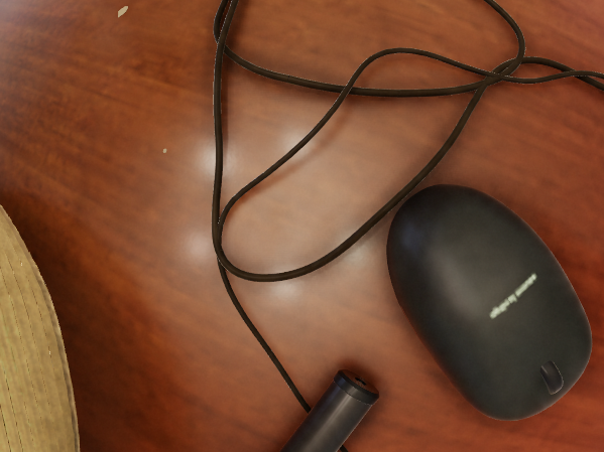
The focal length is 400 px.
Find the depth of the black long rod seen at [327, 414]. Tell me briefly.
Roughly 14.1 cm from the viewpoint.
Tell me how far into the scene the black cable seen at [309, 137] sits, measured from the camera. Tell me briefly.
15.8 cm or so.
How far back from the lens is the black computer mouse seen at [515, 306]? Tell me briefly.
Looks like 12.2 cm.
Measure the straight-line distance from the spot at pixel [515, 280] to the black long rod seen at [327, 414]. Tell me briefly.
8.4 cm
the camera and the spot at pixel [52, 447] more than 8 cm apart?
Yes.
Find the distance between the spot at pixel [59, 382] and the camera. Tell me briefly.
Estimated at 12.6 cm.
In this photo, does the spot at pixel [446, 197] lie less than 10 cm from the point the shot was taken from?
No.
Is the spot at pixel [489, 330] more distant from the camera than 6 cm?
Yes.
